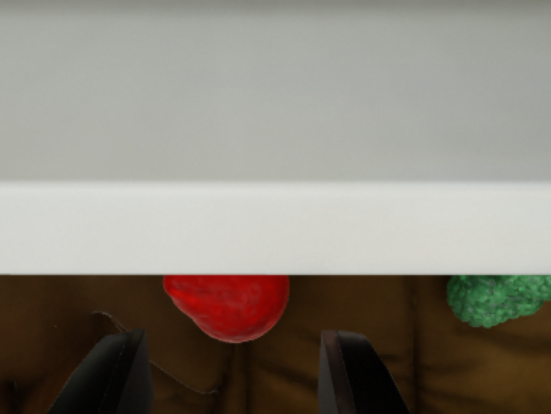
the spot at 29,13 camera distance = 0.119 metres
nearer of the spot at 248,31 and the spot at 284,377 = the spot at 248,31
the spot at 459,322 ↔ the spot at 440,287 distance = 0.015 metres
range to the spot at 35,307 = 0.173 metres
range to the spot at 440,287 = 0.176 metres
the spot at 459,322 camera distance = 0.178 metres
